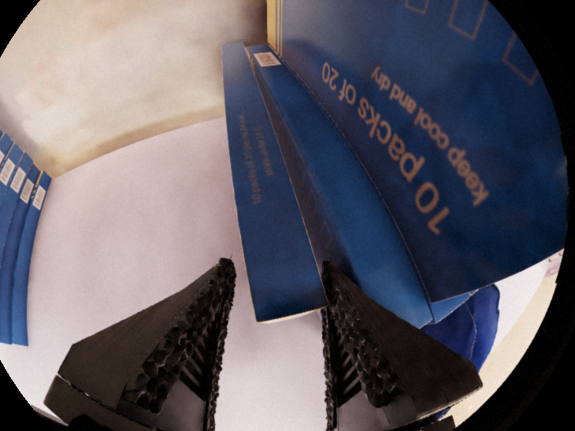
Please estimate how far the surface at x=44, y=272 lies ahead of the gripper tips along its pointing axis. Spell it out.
eighteen millimetres
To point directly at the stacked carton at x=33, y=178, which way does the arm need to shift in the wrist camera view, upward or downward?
up
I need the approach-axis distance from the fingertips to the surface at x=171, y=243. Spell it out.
seventy-four millimetres
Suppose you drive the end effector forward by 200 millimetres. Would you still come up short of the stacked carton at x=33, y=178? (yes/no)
no
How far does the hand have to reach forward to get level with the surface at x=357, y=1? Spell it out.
twenty millimetres
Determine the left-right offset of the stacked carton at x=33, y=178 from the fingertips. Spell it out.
left four hundred four millimetres
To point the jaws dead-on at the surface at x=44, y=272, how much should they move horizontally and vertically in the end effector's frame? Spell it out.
left three hundred six millimetres, down seventy-five millimetres
